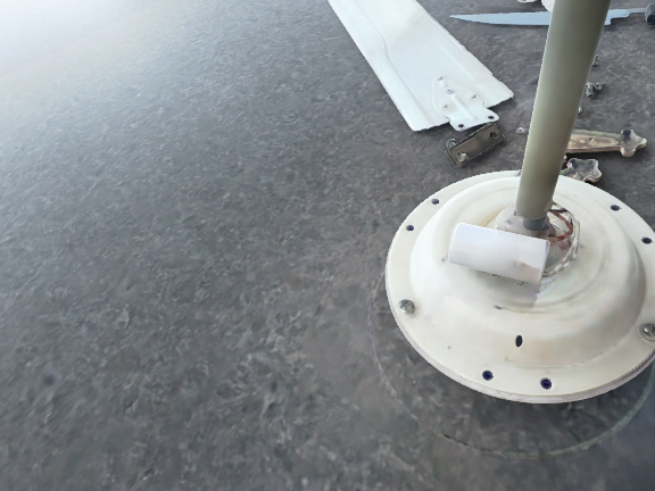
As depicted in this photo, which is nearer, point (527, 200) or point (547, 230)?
point (527, 200)

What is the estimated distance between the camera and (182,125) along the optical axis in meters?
0.625

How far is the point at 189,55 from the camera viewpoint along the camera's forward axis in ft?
2.440

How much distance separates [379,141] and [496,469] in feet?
1.133

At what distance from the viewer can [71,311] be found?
1.533ft

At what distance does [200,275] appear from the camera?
1.495ft

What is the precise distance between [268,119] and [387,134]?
6.37 inches

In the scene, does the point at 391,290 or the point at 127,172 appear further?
the point at 127,172

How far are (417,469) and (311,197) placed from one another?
28.1 centimetres

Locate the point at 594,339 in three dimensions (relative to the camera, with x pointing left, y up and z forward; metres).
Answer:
(-0.161, -0.056, 0.271)

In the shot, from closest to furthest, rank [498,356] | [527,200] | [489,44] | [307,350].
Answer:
[527,200], [498,356], [307,350], [489,44]

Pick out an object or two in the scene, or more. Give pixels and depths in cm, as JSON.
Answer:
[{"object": "white fan blade", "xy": [459, 86], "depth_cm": 52.6}, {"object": "white fan motor", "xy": [471, 265], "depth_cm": 27.9}, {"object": "flat metal plate", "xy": [465, 154], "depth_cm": 46.2}, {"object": "metal bracket", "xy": [579, 142], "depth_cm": 43.6}]

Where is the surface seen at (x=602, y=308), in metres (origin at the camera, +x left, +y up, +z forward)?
(-0.163, -0.037, 0.266)

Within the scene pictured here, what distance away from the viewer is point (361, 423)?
33.3cm

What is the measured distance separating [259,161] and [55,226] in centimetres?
25.7

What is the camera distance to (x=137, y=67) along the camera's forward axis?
75.9cm

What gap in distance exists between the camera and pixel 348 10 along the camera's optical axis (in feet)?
2.284

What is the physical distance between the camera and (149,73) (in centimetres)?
73.7
